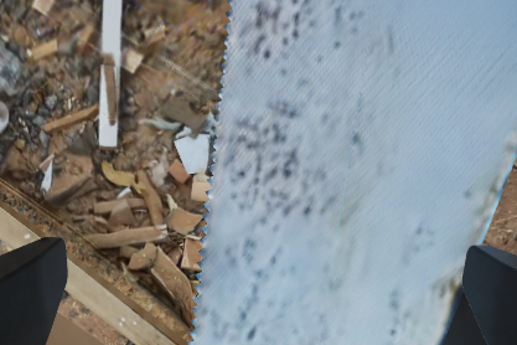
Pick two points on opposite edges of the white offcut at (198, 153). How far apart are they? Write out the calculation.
Physical size: about 7.2 cm
Endpoints: (192, 135), (204, 168)
Apparent size = sqrt((204 - 192)^2 + (168 - 135)^2) = 35 px
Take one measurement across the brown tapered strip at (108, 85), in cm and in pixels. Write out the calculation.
Physical size: about 11.8 cm
Endpoints: (107, 122), (109, 65)
Apparent size = sqrt((109 - 107)^2 + (122 - 65)^2) = 57 px
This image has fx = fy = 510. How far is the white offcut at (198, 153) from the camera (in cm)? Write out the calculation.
Depth = focal length * physical size / apparent size = 510 * 7.2 / 35 = 104.9 cm
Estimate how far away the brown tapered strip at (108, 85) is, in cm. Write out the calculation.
Depth = focal length * physical size / apparent size = 510 * 11.8 / 57 = 105.6 cm
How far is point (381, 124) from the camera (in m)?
0.146
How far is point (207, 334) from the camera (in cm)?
16.0
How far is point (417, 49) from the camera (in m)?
0.142
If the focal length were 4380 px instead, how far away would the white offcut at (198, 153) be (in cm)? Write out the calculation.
Depth = focal length * physical size / apparent size = 4380 * 7.2 / 35 = 901.0 cm
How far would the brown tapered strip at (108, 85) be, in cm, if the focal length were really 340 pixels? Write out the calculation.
Depth = focal length * physical size / apparent size = 340 * 11.8 / 57 = 70.4 cm
